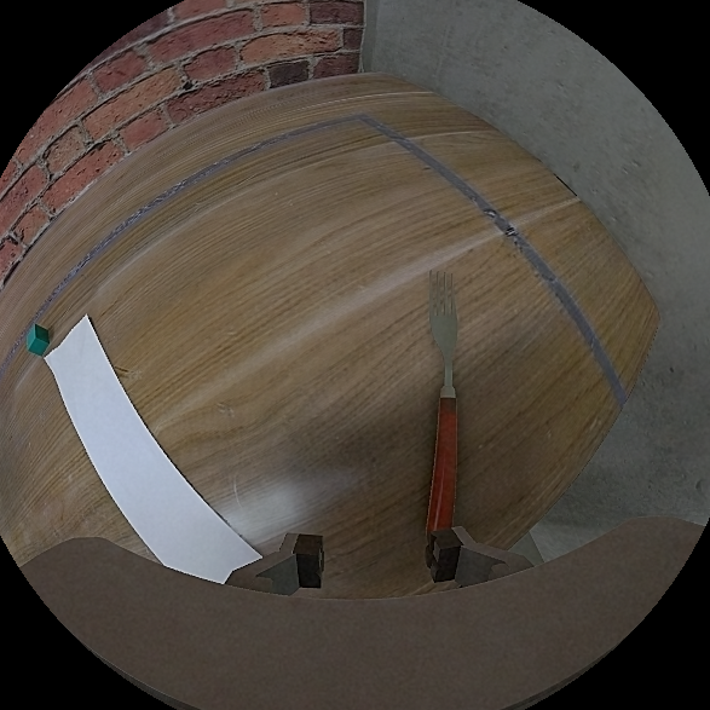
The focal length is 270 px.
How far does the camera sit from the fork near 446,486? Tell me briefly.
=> Looks like 14.8 cm.
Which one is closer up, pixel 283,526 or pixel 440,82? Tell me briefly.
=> Should be pixel 283,526.
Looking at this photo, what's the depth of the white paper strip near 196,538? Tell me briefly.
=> Maybe 13.9 cm.
